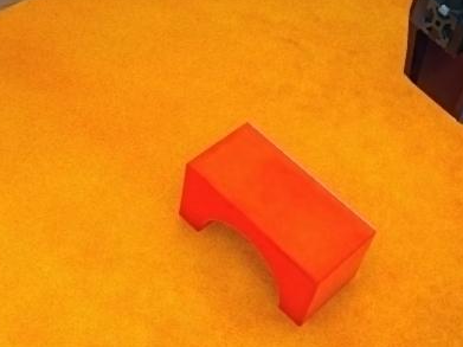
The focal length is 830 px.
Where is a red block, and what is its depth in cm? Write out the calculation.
Pixel: (265, 210)
Endpoints: (202, 152), (344, 285)
Apparent span = sqrt((344 - 202)^2 + (285 - 152)^2) = 195 px
Physical span ≈ 6.3 cm
Depth = focal length * physical span / apparent span = 830 * 6.3 / 195 = 26.8 cm
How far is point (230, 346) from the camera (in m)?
0.260
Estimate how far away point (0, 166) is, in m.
0.287
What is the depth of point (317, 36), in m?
0.355
